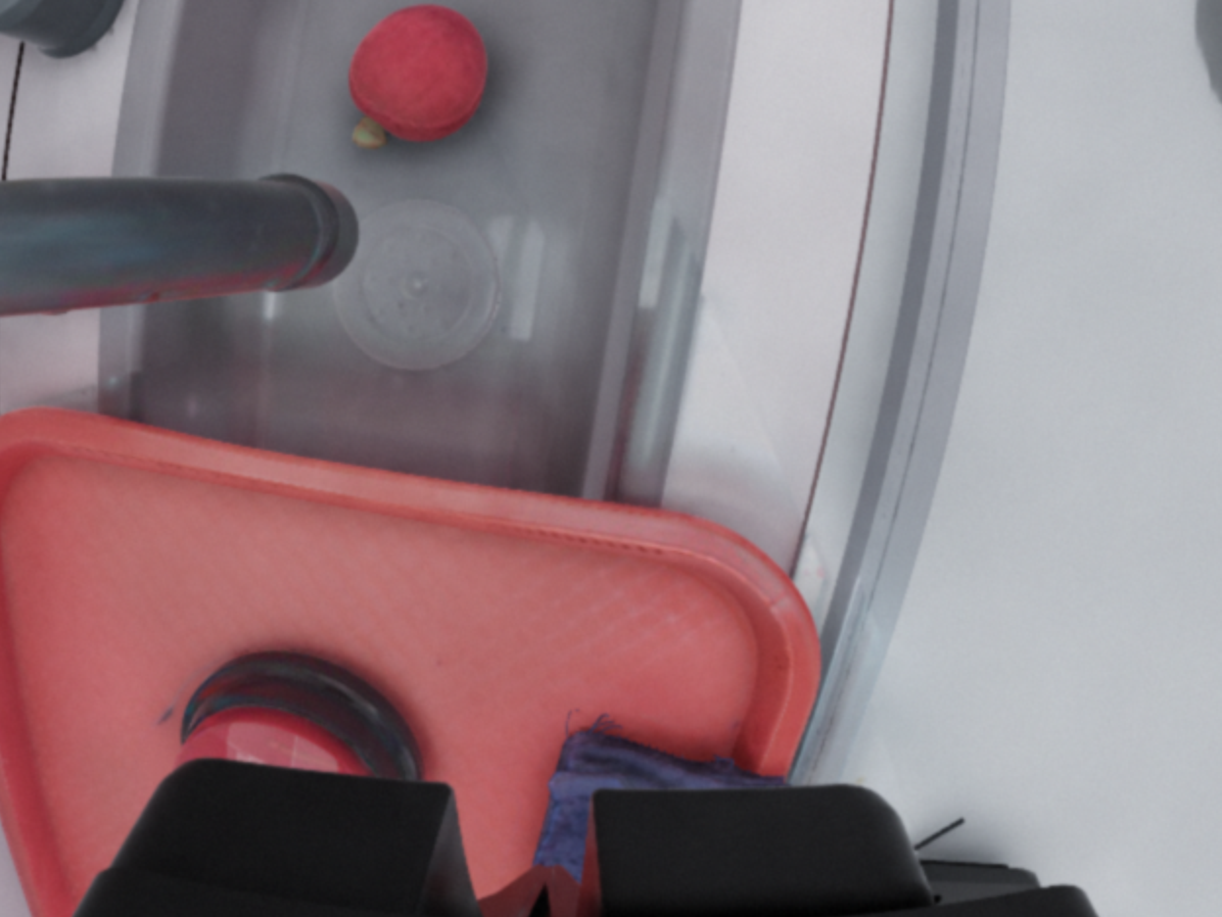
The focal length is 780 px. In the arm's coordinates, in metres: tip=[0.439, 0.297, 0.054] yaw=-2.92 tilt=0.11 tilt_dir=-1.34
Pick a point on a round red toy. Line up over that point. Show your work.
Round red toy: at (408, 69)
Going straight down, the gripper lands at: (559, 663)
Offset right in the picture: about -0.050 m
Offset up in the picture: about 0.178 m
Picture right, in the arm's axes = (cos(yaw), sin(yaw)) = (cos(-2.92), sin(-2.92)) = (-0.976, -0.220)
Picture up, in the arm's axes = (-sin(yaw), cos(yaw)) = (0.220, -0.976)
Move = offset right * picture right + offset up * picture up = -0.050 * (-0.976, -0.220) + 0.178 * (0.220, -0.976) = (0.088, -0.163) m
Goal = tip + move = (0.439, 0.297) + (0.088, -0.163) = (0.527, 0.134) m
Length of the move = sqrt(0.088^2 + (-0.163)^2) = 0.185 m
Already lined up (within 0.02 m)? 0.185 >= 0.02, so no
